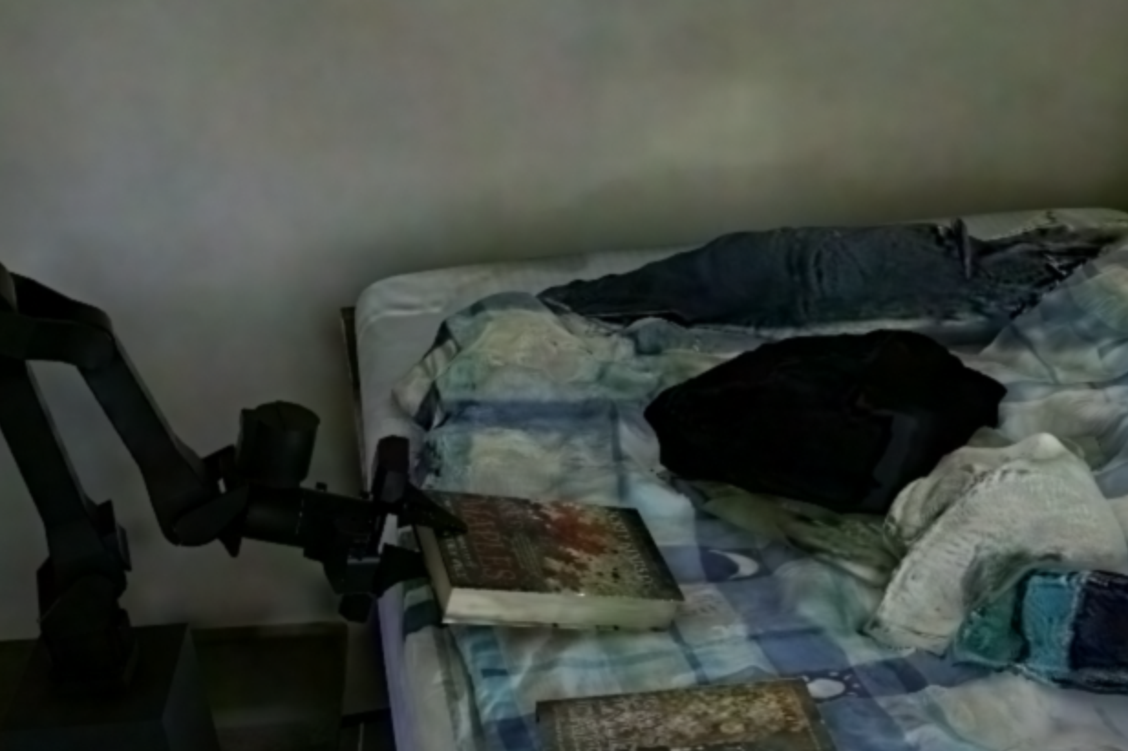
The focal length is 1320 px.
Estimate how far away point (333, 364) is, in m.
2.140
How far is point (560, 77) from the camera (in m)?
1.988
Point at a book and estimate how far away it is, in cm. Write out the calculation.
Position in the image: (578, 576)
Edge pixels: (420, 554), (674, 577)
Span in pixels = sqrt((674 - 420)**2 + (577 - 554)**2) = 255 px
Real span ~ 25.3 cm
Depth = focal length * real span / span in pixels = 1320 * 25.3 / 255 = 131.0 cm
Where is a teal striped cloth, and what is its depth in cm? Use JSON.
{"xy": [1114, 644], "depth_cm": 125.7}
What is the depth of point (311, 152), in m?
1.943
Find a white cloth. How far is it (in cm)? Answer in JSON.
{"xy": [1046, 505], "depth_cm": 139.3}
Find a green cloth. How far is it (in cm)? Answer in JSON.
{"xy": [861, 536], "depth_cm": 142.9}
